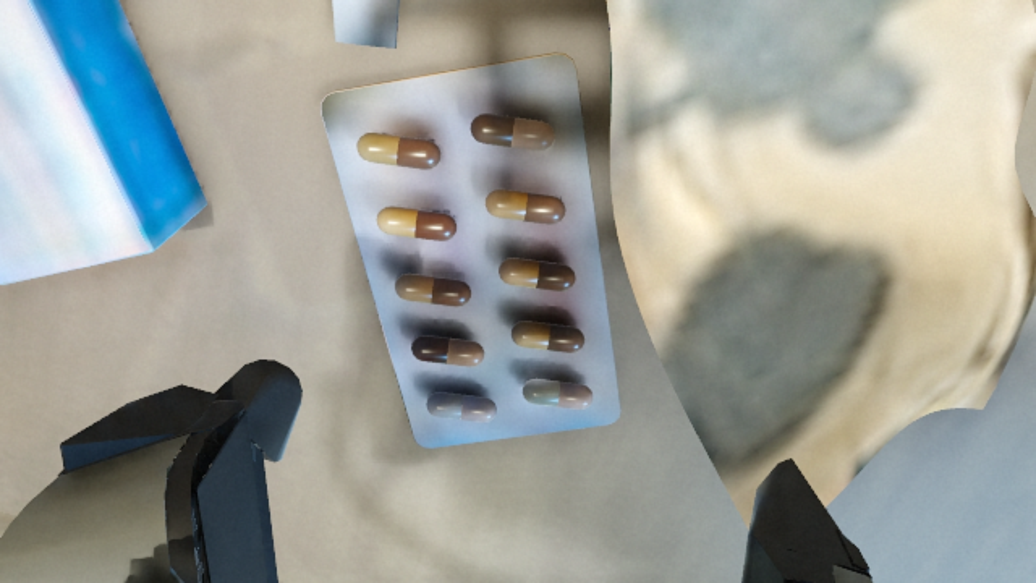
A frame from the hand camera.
estimated width of the small blister pack at 462,276 (centimetres) ... 5
distance camera to the small blister pack at 462,276 (centimetres) ... 18
